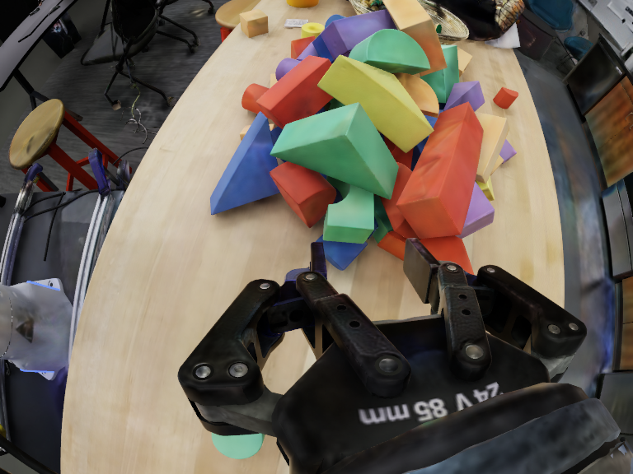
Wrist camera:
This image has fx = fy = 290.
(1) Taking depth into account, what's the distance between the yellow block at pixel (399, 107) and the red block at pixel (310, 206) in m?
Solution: 0.114
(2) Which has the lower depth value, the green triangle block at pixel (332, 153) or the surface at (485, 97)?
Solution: green triangle block at pixel (332, 153)
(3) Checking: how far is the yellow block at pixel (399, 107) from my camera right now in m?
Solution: 0.221
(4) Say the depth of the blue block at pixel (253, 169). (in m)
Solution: 0.255
